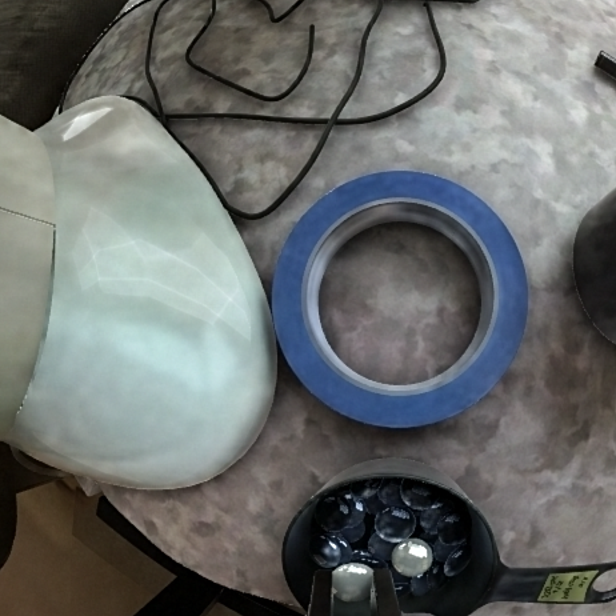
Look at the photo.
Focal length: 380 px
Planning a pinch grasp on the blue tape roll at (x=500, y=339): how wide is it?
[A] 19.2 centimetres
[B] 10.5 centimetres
[B] 10.5 centimetres
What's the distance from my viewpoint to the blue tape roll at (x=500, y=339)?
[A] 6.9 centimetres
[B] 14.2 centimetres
[B] 14.2 centimetres
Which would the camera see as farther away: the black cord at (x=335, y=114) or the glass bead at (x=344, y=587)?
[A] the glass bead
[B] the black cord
[B] the black cord
